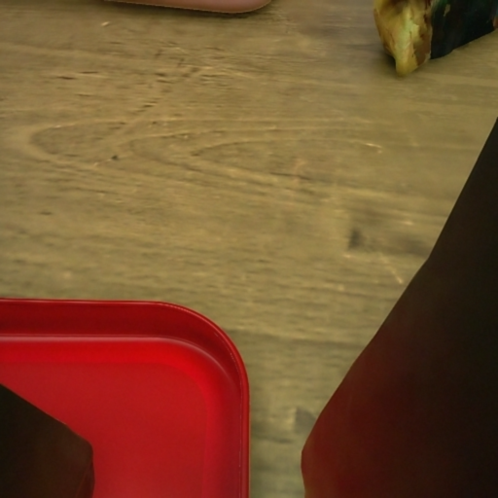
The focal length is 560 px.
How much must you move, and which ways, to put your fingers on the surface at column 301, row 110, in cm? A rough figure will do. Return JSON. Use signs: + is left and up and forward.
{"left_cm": -3, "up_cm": 5, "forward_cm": 13}
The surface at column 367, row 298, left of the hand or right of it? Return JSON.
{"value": "right"}
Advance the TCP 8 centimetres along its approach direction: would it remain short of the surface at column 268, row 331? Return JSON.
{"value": false}
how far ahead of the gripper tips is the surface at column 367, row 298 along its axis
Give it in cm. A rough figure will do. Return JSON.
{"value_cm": 6}
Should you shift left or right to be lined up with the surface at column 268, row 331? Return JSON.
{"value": "right"}
